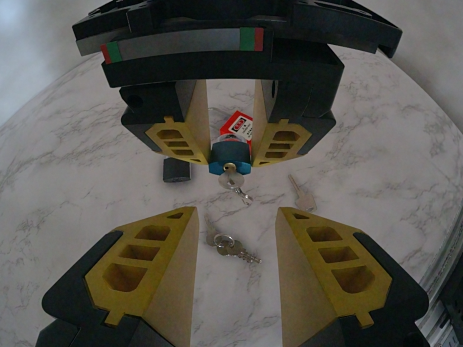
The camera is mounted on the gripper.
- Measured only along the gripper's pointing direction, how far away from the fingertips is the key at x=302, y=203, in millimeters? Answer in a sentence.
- In the pointing direction, the distance still to close between the jaws and the key at x=302, y=203 is 102 millimeters.
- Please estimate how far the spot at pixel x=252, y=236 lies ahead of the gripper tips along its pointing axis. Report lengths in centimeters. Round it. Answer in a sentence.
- The remaining forward travel before the fingers are even with the spot at pixel x=252, y=236 is 7 centimeters.
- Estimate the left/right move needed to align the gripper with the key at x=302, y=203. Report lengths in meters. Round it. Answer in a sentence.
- Lining my fingers up with the key at x=302, y=203 takes a sideways move of 0.07 meters right.
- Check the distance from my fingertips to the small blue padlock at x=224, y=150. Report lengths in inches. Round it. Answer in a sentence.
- The straight-line distance between the gripper tips and the small blue padlock at x=224, y=150 is 2 inches.
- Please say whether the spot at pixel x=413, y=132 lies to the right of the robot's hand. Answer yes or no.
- Yes
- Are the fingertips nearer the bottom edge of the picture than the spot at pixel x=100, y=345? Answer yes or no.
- No.
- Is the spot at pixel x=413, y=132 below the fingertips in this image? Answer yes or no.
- No.
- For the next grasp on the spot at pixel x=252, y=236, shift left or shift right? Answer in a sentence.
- To bring the tool in line with the spot at pixel x=252, y=236, nudge it right.
